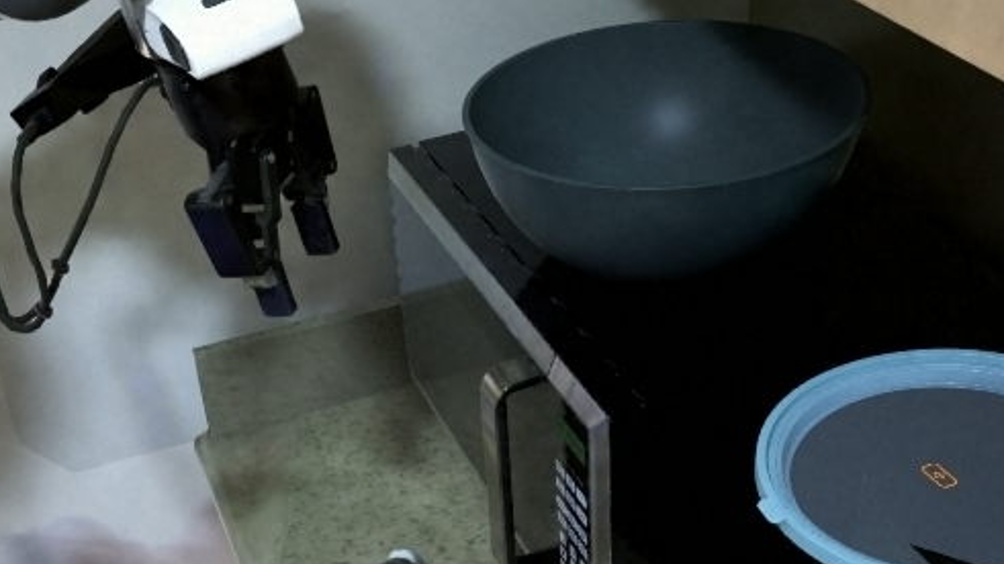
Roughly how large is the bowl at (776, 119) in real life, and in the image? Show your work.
Real span ≈ 25.9 cm
Opposite edges: (474, 153), (852, 153)
Span in pixels = 852 − 474 = 378 px
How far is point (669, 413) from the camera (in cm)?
103.1
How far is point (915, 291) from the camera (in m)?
1.100
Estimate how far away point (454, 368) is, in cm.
134.6
